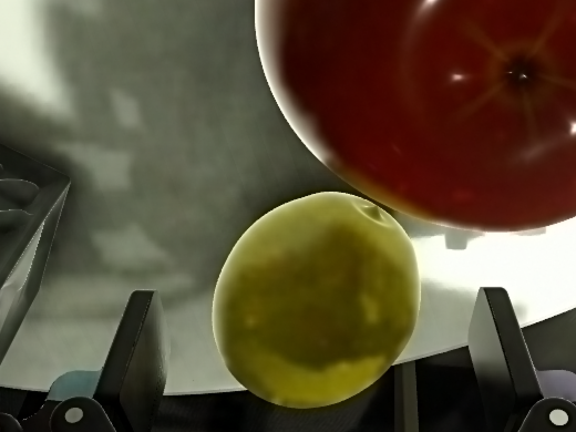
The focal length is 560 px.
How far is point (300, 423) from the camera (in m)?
1.47
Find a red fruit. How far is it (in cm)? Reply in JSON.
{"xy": [559, 49], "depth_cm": 6.5}
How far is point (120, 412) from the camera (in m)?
0.11
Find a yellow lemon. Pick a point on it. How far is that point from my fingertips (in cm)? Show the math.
Where the fingertips would meet: at (318, 284), depth ≈ 15.2 cm
Yellow lemon: at (339, 260), depth ≈ 12.4 cm
Ahead = object depth - fingertip depth = 12.4 - 15.2 = -2.8 cm
Right of the fingertips ≈ 0.5 cm
Down from the fingertips ≈ -0.8 cm
Total distance = √(ahead² + right² + down²) = √((-2.8)² + 0.5² + (-0.8)²) = 3.0 cm
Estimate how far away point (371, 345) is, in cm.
12.6
